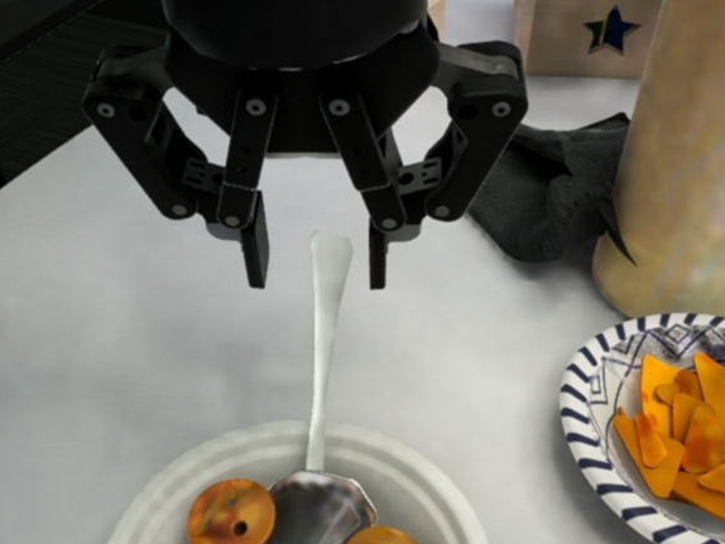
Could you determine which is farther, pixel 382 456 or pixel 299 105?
pixel 382 456

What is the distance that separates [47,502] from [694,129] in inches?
13.95

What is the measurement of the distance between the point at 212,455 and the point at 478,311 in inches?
7.89

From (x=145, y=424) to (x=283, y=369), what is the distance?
80 mm

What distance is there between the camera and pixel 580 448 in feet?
1.149

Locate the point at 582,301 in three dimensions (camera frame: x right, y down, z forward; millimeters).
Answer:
(130, 17, 466)

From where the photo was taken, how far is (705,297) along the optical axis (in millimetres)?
420

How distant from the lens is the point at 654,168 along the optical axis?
392mm

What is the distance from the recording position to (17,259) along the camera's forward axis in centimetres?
50.0

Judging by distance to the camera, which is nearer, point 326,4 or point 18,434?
point 326,4

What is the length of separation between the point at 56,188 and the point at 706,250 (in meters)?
0.432

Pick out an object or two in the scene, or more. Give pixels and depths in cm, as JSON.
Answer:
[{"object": "cake server", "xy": [308, 524], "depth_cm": 31.1}]

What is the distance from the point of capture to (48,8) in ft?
1.887

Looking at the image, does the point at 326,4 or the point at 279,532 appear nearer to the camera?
the point at 326,4

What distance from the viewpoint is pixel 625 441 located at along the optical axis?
366 millimetres

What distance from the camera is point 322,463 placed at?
12.71 inches

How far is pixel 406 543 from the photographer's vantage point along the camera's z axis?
0.995 ft

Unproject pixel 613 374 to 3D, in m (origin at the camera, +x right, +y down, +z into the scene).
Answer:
(0.125, 0.051, 0.394)
